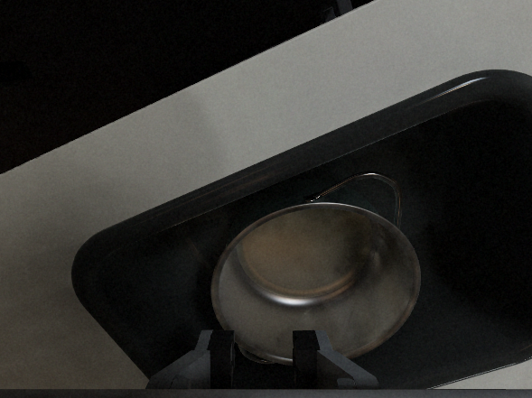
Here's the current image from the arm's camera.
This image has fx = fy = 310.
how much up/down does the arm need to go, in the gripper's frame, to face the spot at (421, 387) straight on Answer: 2.3 inches down
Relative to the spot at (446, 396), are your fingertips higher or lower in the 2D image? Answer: higher
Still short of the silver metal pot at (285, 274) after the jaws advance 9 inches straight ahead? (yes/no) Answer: no
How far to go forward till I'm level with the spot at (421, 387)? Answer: 1.8 inches
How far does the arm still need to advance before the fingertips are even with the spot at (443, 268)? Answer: 3.7 inches
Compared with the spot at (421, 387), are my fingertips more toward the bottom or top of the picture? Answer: top
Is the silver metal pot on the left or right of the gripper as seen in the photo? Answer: right
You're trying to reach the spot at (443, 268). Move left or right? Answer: right
